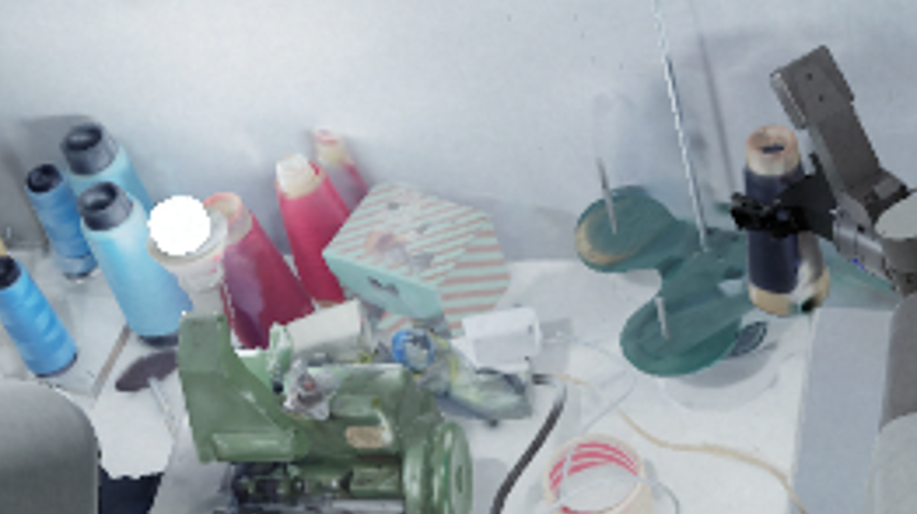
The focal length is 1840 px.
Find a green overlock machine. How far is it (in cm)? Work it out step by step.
Pixel: (400, 484)
Opposite edges: (175, 440), (471, 492)
Span in pixels = √((471 − 175)² + (492 − 440)²) = 301 px
Actual span ≈ 26.5 cm
Distance from the camera = focal length × actual span ÷ span in pixels = 1840 × 26.5 ÷ 301 = 162.0 cm
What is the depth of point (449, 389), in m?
1.68
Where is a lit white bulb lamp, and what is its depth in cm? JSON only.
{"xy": [190, 229], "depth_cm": 157.7}
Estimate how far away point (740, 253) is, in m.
1.65
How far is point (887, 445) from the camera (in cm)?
113.5
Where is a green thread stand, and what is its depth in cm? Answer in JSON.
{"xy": [628, 229], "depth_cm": 169.3}
